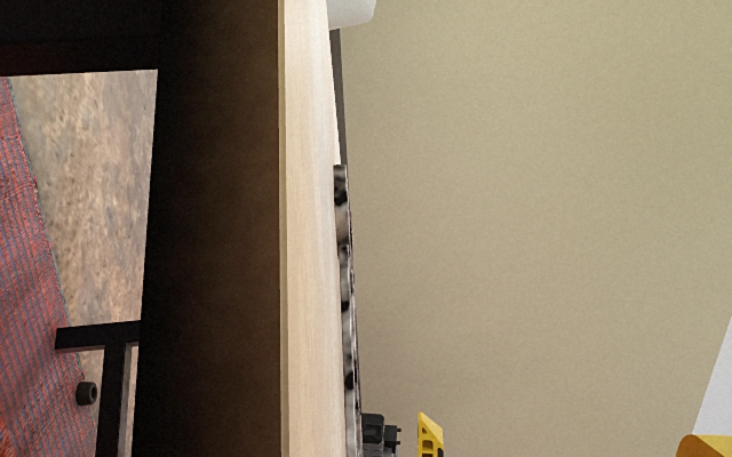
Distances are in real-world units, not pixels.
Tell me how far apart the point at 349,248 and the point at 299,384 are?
203mm

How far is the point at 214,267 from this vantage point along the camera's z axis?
93 mm

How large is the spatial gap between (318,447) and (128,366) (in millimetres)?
576

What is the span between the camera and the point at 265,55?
105mm

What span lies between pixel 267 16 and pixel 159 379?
0.057 m

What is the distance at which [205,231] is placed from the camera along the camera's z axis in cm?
9.5

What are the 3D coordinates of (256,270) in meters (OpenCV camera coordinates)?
(-0.015, 0.006, 0.093)

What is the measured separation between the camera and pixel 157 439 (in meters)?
0.085

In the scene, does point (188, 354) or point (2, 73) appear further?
point (2, 73)

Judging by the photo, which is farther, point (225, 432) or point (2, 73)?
point (2, 73)

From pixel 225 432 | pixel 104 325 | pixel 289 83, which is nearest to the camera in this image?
pixel 225 432

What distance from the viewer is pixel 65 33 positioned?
0.238m

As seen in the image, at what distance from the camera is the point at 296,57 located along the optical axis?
12.9cm

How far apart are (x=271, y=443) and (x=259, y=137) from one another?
0.043 meters

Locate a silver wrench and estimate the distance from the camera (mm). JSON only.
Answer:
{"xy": [348, 376], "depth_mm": 274}

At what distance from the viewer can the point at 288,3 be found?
0.117m

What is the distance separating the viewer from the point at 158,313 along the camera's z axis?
3.57 inches

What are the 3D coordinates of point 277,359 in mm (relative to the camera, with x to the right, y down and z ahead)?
(-11, 17, 88)
